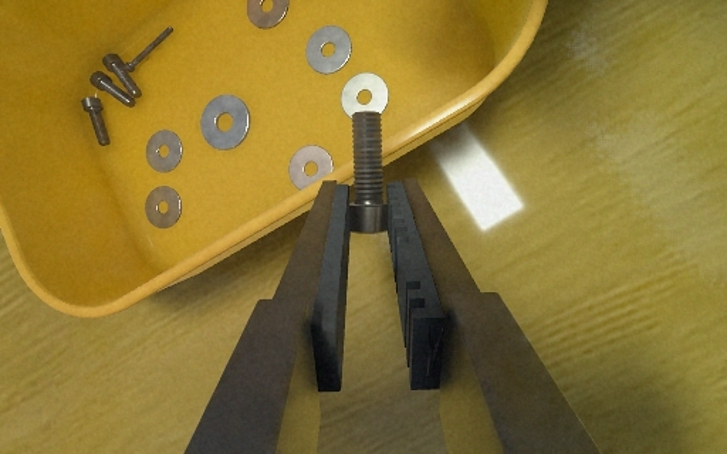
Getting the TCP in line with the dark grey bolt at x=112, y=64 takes 145 mm to the left and 29 mm up.
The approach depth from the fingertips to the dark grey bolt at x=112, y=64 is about 147 mm.
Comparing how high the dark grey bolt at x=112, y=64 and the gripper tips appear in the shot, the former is higher.
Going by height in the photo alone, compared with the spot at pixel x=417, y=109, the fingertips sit lower.
